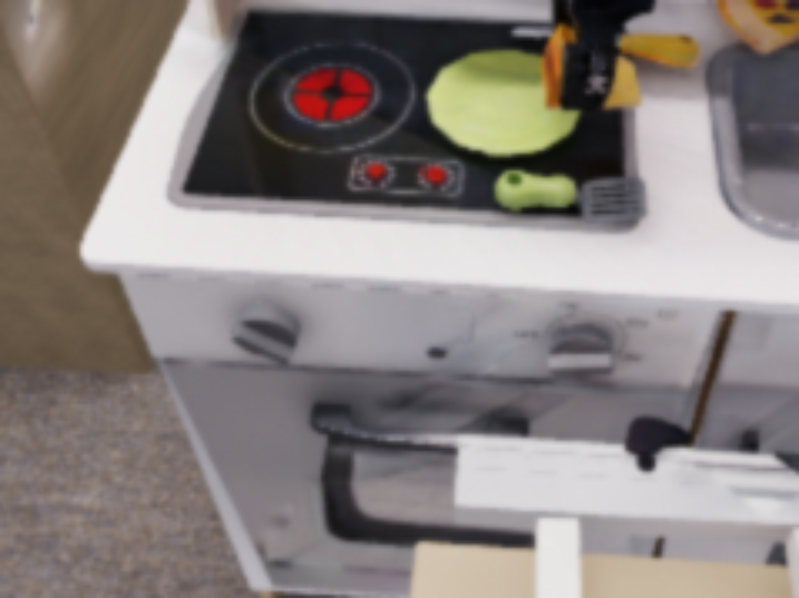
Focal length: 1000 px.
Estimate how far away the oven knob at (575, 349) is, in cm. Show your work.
True size ≈ 3.8 cm
Opposite edges: (549, 349), (615, 349)
Size in the image = 615 - 549 = 66 px
Depth = focal length · true size / size in the image = 1000 · 3.8 / 66 = 57.6 cm
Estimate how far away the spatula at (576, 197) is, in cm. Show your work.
True size ≈ 8.9 cm
Opposite edges: (495, 193), (647, 202)
Size in the image = √((647 - 495)² + (202 - 193)²) = 152 px
Depth = focal length · true size / size in the image = 1000 · 8.9 / 152 = 58.6 cm
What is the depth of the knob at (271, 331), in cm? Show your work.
True size ≈ 3.9 cm
Opposite edges: (234, 317), (297, 341)
Size in the image = √((297 - 234)² + (341 - 317)²) = 67 px
Depth = focal length · true size / size in the image = 1000 · 3.9 / 67 = 58.2 cm
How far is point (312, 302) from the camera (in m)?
0.58
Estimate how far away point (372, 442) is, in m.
0.63
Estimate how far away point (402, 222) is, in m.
0.59
